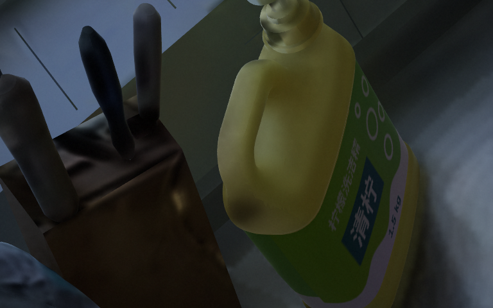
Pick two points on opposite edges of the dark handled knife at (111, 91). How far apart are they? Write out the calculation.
Actual span ≈ 1.8 cm
Endpoints: (95, 97), (121, 88)
Span in the image = √((121 − 95)² + (97 − 88)²) = 28 px
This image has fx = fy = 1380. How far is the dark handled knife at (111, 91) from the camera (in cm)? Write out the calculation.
Distance = focal length × actual span / span in the image = 1380 × 1.8 / 28 = 88.7 cm
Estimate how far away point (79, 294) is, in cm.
89.5
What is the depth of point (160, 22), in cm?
83.3
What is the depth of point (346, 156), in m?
0.90
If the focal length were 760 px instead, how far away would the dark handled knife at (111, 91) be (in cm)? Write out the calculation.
Distance = focal length × actual span / span in the image = 760 × 1.8 / 28 = 48.9 cm
